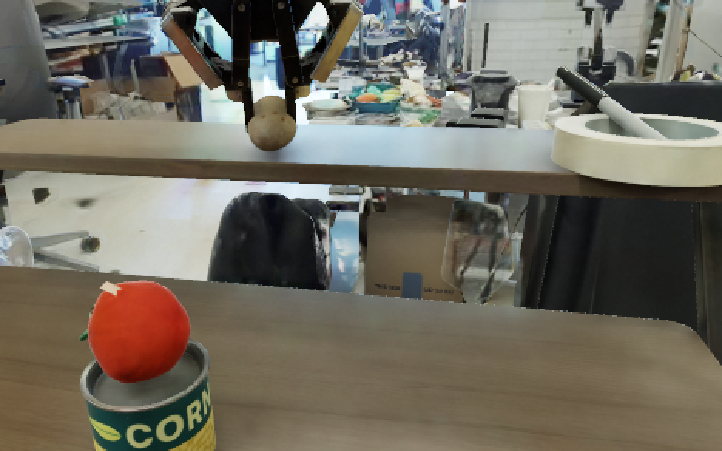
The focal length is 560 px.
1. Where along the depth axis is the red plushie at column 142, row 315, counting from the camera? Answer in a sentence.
It's 261mm away.
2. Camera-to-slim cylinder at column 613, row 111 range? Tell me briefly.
Roughly 414mm.
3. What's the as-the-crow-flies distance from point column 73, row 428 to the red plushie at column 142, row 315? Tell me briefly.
Best guess: 124mm.
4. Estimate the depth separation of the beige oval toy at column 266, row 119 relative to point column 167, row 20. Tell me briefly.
Roughly 56mm farther from the camera.
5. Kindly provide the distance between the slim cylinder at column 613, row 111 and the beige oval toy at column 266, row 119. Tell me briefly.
Best guess: 247mm.
